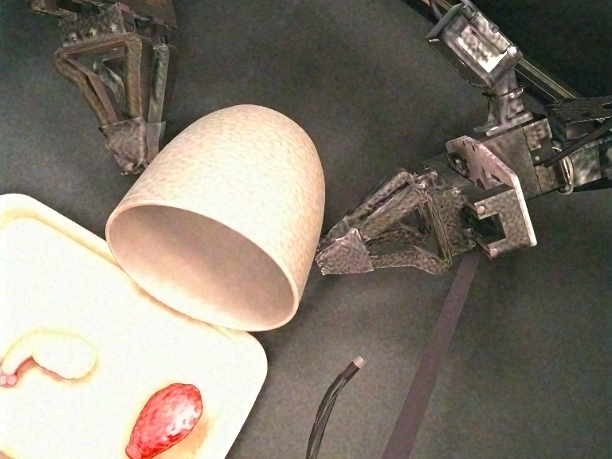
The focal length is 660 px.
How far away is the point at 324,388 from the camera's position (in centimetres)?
47.0

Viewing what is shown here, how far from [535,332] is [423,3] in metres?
0.280

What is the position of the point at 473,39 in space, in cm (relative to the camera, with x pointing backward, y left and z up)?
(-38.0, -9.6, 10.9)

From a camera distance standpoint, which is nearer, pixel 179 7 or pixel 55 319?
pixel 55 319

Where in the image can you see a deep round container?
(209, 222)

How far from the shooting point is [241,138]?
1.261 ft

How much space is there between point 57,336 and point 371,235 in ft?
0.687

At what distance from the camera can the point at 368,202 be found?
0.440 metres

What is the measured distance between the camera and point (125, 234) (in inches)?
16.41

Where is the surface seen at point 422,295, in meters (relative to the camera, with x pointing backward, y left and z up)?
(-0.503, -0.089, -0.050)

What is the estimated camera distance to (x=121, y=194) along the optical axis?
18.53 inches

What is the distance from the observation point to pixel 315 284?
0.486 metres

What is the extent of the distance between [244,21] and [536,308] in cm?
32.3

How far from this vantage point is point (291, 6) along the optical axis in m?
0.537

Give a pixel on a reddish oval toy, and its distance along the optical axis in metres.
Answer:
(174, 413), 0.410 metres

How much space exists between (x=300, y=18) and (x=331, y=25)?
0.027 m

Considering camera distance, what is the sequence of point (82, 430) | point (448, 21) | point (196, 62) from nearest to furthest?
point (448, 21) < point (82, 430) < point (196, 62)

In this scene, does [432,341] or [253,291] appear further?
[253,291]

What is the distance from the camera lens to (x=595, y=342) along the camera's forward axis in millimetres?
526
